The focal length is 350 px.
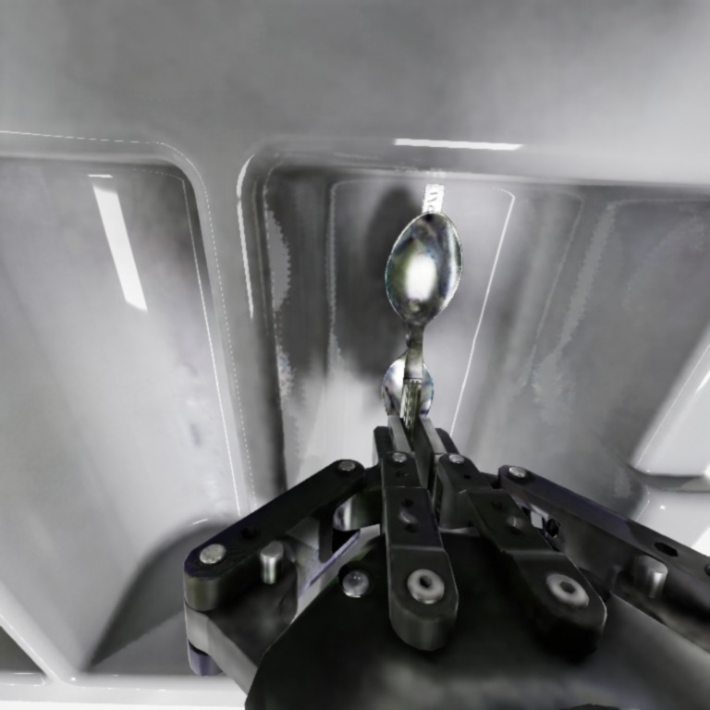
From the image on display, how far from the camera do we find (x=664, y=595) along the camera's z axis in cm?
8.1

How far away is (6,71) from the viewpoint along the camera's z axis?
0.199 ft

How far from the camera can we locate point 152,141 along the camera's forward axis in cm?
6.6

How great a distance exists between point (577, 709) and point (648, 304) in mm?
109

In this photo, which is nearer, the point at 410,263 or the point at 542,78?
the point at 542,78

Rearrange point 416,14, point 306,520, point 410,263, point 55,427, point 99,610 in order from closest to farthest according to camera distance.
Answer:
point 416,14 → point 306,520 → point 410,263 → point 55,427 → point 99,610

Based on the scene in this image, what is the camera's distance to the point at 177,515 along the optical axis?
0.256 m

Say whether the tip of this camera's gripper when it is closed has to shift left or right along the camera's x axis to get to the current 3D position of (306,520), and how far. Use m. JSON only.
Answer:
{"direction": "left", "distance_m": 0.037}

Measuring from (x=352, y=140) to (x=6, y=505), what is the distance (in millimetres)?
198

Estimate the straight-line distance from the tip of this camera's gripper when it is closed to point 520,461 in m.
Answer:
0.058

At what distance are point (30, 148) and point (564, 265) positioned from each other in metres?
0.162

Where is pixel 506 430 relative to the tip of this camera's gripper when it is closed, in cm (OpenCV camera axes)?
(5.5, 0.0, 1.7)

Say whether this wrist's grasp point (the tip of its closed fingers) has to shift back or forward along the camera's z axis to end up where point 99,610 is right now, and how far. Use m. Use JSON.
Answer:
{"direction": "forward", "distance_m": 0.042}

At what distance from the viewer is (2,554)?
5.86 inches

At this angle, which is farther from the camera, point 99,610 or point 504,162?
point 99,610

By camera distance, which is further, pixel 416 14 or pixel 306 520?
pixel 306 520

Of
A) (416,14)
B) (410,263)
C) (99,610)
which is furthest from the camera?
(99,610)

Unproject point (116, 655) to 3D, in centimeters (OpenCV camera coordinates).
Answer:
(-13.8, 17.4, 20.3)

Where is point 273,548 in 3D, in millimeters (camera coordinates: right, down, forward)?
(-19, 44, 80)

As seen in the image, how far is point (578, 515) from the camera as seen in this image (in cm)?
9.5

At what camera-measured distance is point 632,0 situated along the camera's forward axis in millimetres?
56

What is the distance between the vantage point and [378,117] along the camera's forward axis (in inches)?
2.51

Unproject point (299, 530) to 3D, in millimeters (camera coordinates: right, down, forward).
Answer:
(-14, 45, 89)

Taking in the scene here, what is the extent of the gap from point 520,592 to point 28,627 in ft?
0.739

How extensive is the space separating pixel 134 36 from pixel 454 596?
0.359ft

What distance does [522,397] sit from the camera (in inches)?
6.60

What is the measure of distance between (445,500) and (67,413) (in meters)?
0.182
